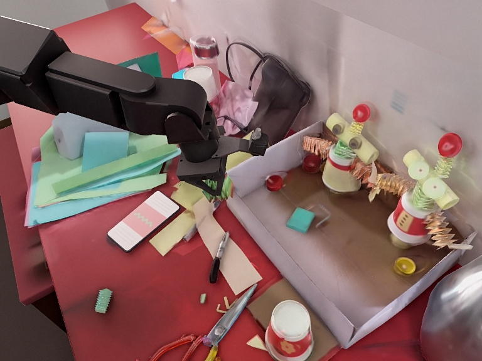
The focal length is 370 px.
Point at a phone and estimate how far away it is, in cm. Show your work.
Position in the image: (128, 230)
Edge pixels: (116, 244), (170, 198)
Apparent span = sqrt((170 - 116)^2 + (244 - 198)^2) = 71 px
True span ≈ 14.5 cm
Depth = focal length * true span / apparent span = 370 * 14.5 / 71 = 75.6 cm
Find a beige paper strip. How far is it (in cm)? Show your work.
Position in the image: (238, 263)
Edge pixels: (222, 274), (246, 257)
Apparent span = sqrt((246 - 222)^2 + (274 - 257)^2) = 29 px
True span ≈ 5.5 cm
Depth = focal length * true span / apparent span = 370 * 5.5 / 29 = 70.2 cm
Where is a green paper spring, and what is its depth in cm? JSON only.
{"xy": [226, 190], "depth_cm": 62.4}
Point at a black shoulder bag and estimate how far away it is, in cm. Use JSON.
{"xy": [267, 111], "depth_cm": 85.5}
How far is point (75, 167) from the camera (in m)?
0.904
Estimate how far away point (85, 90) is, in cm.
49.0
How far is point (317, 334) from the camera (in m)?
0.573
